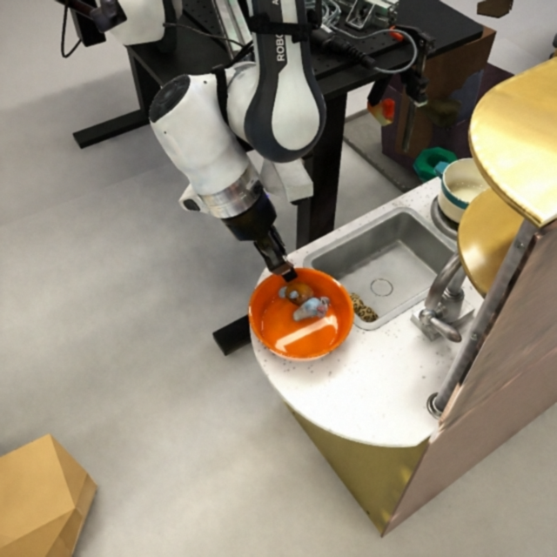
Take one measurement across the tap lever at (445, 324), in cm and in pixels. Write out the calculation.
Real span ~ 6.6 cm
Endpoints: (422, 309), (459, 333)
Span in pixels = sqrt((459 - 422)**2 + (333 - 309)**2) = 44 px
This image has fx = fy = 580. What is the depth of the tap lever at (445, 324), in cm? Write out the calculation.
Distance from the camera = focal length * real span / span in pixels = 580 * 6.6 / 44 = 87.0 cm
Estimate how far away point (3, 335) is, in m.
1.589
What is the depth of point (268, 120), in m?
0.659
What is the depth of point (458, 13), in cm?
115.3
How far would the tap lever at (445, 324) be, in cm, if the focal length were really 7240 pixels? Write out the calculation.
Distance from the camera = focal length * real span / span in pixels = 7240 * 6.6 / 44 = 1086.0 cm
